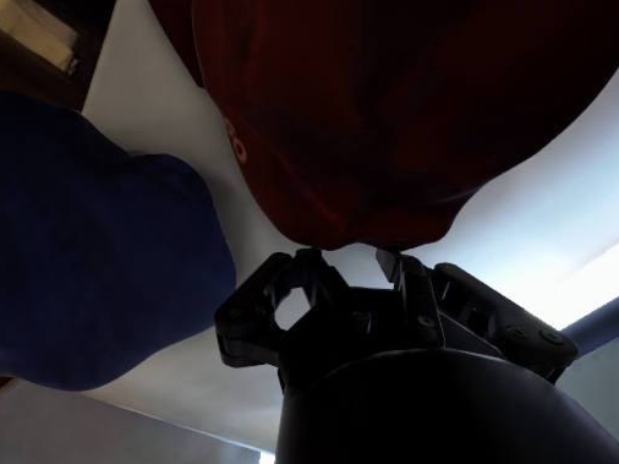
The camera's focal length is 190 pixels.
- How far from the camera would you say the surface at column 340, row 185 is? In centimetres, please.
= 12.7
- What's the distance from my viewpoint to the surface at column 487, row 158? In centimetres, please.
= 8.7
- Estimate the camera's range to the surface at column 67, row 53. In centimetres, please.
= 70.2
